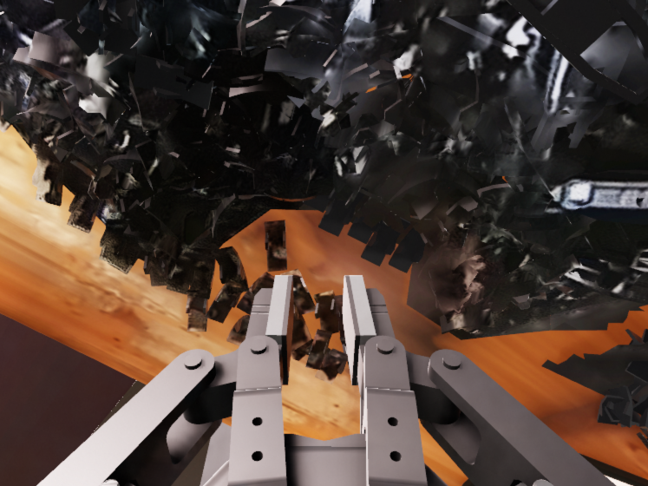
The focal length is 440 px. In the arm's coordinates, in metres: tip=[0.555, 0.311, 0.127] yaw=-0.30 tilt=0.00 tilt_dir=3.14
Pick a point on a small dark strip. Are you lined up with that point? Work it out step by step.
Small dark strip: at (280, 253)
Where the gripper would land: (316, 217)
Offset right in the image ≈ -0.020 m
Offset up in the image ≈ -0.021 m
Image right, in the arm's axes = (cos(yaw), sin(yaw)) = (cos(-0.30), sin(-0.30)) = (0.955, -0.296)
Image up, in the arm's axes = (-sin(yaw), cos(yaw)) = (0.296, 0.955)
Move = offset right × image right + offset up × image up = -0.020 × (0.955, -0.296) + (-0.021) × (0.296, 0.955) = (-0.025, -0.014) m
Target = tip + move = (0.555, 0.311) + (-0.025, -0.014) = (0.530, 0.297) m
Length of the move = √((-0.025)² + (-0.014)²) = 0.029 m
Lined up (within 0.02 m)? 0.029 ≥ 0.02, so no
